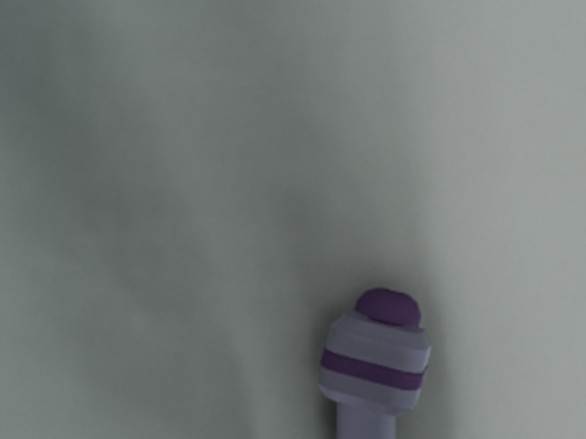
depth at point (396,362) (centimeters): 10.0
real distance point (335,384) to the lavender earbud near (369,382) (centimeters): 0.4
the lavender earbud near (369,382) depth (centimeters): 10.0
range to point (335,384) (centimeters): 10.2
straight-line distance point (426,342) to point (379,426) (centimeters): 1.3
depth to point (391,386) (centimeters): 10.0
